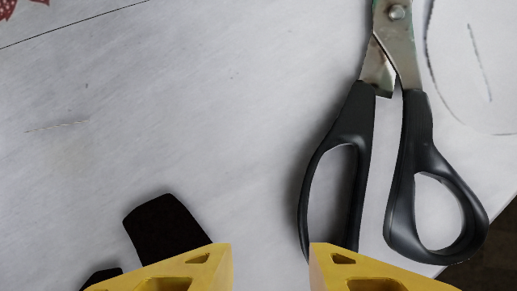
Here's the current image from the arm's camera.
fingertip offset to the surface at column 66, row 61	left 10.5cm, then up 3.2cm, then forward 9.9cm
vertical error from the tool axis to the surface at column 228, row 90, wrist view	up 2.1cm
the black handled scissors @ column 398, row 234 forward distance from tips along the tool axis	3.8cm
jaw tips to the surface at column 481, row 193 forward along the gripper's pointing direction	5.7cm
left or right from the fingertips to the black handled scissors @ column 398, row 234	right
required lateral move for the surface at column 228, row 90	left
